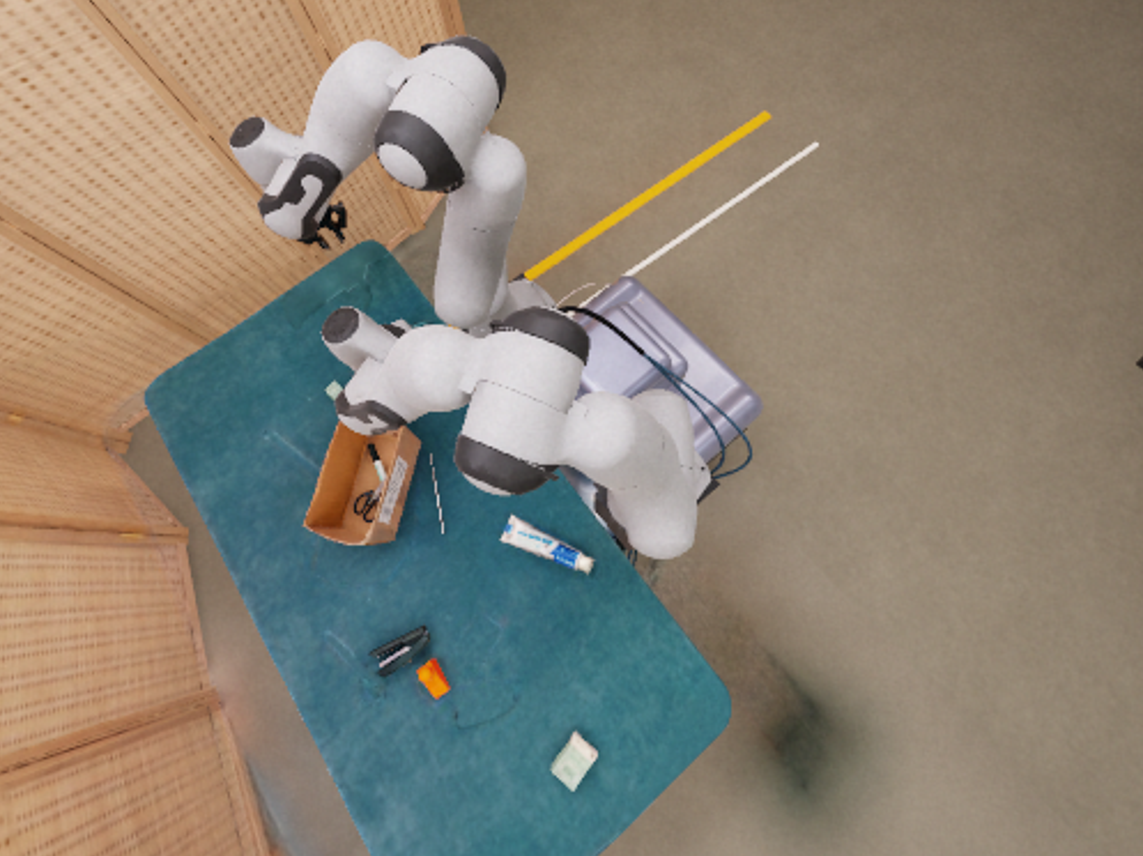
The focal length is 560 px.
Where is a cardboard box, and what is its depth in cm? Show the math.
Location: (336, 493)
Endpoints: (322, 470), (406, 493)
Span in the image = sqrt((406 - 322)^2 + (493 - 470)^2) = 87 px
Real span ≈ 18.0 cm
Distance = focal length * real span / span in the image = 560 * 18.0 / 87 = 115.9 cm
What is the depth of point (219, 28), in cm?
132.2
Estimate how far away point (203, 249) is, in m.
1.75
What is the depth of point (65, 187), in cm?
138.9
